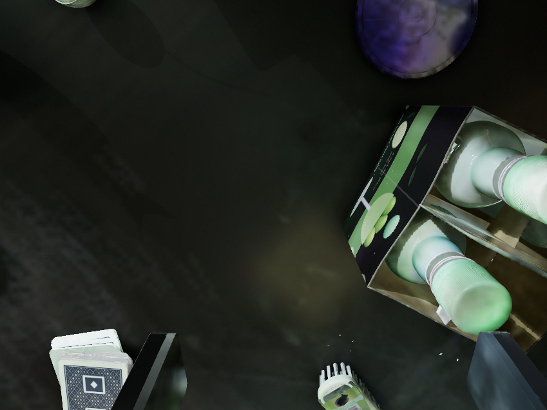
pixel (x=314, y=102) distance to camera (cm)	28.6
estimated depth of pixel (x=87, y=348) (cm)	35.1
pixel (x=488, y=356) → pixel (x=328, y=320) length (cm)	25.3
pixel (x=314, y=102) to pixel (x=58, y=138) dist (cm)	21.0
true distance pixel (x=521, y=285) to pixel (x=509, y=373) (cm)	18.9
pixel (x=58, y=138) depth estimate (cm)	30.5
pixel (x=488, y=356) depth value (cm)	9.4
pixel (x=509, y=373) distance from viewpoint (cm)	8.4
